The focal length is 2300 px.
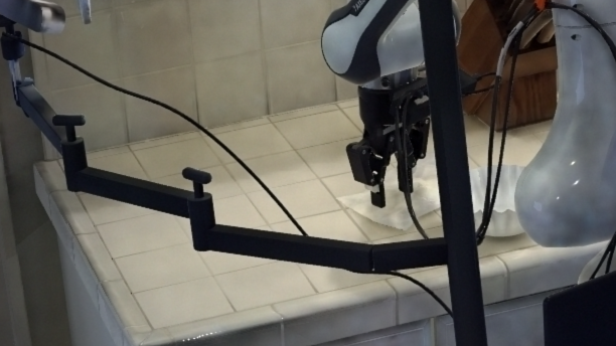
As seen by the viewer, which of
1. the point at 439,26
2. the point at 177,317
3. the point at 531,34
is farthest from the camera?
the point at 531,34

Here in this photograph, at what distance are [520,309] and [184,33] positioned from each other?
71.0 centimetres

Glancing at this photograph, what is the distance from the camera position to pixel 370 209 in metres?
3.189

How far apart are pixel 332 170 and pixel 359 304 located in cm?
40.5

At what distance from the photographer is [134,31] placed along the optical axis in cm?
339.8

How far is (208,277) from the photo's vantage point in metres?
3.056

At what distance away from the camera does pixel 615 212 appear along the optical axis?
8.278 ft

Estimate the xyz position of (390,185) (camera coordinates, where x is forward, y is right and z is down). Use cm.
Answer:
(325.6, 11.6, 1.8)

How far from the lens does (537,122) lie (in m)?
3.416

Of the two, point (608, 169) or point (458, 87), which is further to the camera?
point (608, 169)

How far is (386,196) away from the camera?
3218mm

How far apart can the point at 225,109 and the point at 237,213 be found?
31.4 centimetres

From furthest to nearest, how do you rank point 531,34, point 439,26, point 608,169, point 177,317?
point 531,34
point 177,317
point 608,169
point 439,26

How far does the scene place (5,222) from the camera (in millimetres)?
3443

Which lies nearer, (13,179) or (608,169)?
(608,169)

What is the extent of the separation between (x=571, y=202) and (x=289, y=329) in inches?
22.01

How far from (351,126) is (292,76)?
0.412 feet

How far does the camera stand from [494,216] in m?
3.052

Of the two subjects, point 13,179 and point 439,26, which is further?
point 13,179

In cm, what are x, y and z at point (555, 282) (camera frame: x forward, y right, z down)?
(305.0, 32.7, 14.5)

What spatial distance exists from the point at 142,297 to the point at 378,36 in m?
0.486

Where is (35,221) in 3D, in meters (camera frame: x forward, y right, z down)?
(3.474, -0.410, 0.073)

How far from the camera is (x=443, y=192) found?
221.9cm
